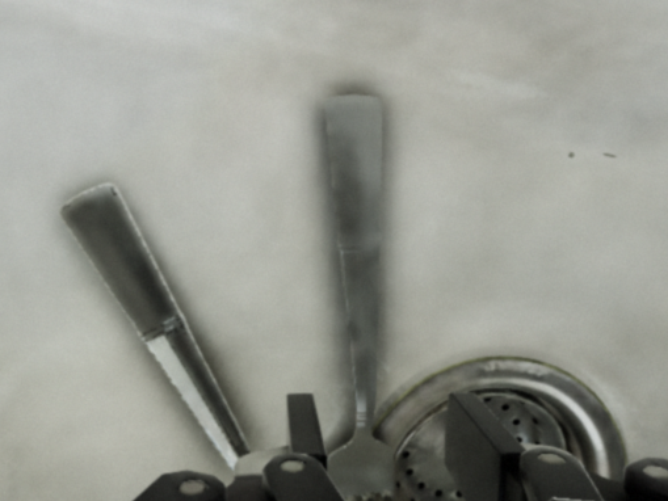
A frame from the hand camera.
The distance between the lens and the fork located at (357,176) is 213 millimeters.
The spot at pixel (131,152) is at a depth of 210 millimeters.
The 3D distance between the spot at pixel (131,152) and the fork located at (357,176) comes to 77 millimeters.
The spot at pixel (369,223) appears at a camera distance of 216 millimeters.
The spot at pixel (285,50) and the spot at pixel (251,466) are 140 millimeters apart.
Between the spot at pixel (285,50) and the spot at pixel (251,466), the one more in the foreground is the spot at pixel (251,466).
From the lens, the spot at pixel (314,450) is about 126 millimeters away.
